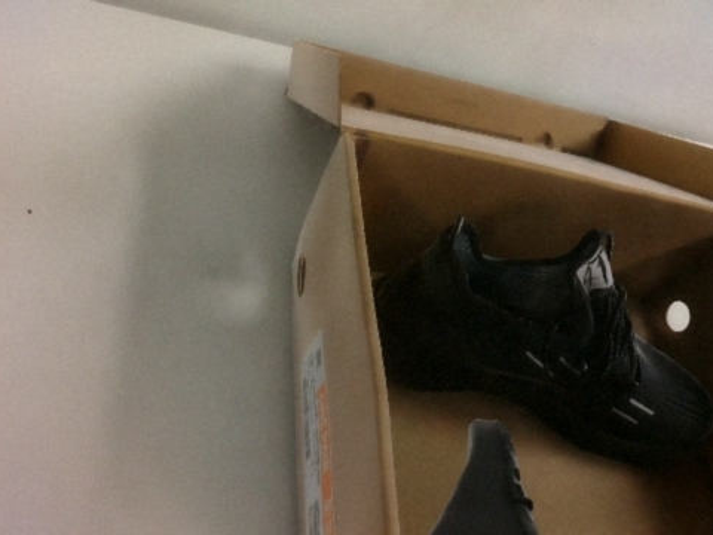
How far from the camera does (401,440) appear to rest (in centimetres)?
34.7

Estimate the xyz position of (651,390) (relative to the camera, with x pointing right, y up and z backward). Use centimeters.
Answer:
(19.3, -8.0, -35.8)

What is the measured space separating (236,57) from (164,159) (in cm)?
13.8

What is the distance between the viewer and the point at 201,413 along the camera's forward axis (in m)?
0.323

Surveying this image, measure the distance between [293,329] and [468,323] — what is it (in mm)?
113

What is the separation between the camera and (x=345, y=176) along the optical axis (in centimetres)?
28.3

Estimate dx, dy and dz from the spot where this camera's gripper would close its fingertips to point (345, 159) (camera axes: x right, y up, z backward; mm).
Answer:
(-60, 93, -176)

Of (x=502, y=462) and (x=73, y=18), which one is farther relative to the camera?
(x=73, y=18)

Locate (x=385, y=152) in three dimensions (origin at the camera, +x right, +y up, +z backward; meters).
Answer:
(0.016, 0.063, -0.313)

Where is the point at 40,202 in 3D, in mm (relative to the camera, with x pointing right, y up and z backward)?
(-191, 39, -362)

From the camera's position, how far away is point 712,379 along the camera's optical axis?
1.360 ft

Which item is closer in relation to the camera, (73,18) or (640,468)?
(640,468)

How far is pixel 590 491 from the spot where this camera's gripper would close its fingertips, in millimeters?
300

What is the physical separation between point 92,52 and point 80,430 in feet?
0.944

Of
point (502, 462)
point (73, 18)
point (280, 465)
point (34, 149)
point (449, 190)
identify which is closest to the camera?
point (502, 462)

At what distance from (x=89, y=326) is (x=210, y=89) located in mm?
221

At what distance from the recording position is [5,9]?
0.438 meters

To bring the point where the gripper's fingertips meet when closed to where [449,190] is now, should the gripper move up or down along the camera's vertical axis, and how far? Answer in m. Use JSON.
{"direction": "up", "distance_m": 0.086}

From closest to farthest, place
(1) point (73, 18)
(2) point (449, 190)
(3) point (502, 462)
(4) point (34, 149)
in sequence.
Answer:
(3) point (502, 462)
(2) point (449, 190)
(4) point (34, 149)
(1) point (73, 18)

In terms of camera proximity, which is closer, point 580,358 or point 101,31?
point 580,358

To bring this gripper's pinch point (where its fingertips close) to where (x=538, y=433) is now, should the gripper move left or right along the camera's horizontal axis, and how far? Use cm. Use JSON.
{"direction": "right", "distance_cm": 7.0}

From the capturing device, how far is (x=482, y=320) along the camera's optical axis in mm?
321

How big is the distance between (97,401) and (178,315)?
0.065 m

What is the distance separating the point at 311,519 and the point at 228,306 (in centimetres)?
14.2

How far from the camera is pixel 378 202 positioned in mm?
349

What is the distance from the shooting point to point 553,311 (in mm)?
403

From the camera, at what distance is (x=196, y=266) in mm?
372
